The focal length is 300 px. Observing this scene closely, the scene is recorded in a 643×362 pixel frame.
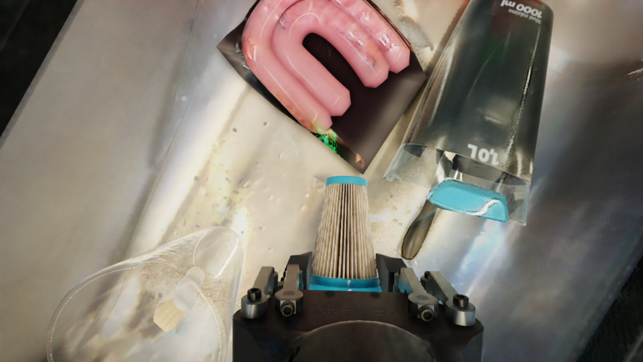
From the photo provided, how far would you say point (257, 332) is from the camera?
0.104 m

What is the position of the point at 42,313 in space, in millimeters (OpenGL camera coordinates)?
(-212, -101, -232)

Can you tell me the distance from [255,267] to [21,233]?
16.8 centimetres

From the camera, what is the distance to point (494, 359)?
229 millimetres

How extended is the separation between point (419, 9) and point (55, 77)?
0.284 m

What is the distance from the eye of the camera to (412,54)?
0.273 meters

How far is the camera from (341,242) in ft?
0.670

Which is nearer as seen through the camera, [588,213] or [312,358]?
[312,358]

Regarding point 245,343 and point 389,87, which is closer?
point 245,343

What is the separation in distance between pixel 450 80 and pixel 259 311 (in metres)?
0.221

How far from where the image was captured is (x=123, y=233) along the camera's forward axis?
0.879 feet

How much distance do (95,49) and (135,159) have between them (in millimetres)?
101

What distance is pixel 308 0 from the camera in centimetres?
25.3

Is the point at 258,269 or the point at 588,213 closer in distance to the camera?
the point at 588,213

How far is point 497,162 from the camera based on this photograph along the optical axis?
0.224 metres

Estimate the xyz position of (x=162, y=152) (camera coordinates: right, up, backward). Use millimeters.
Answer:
(-137, 25, -262)

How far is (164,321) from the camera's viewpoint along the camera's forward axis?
12.5 centimetres
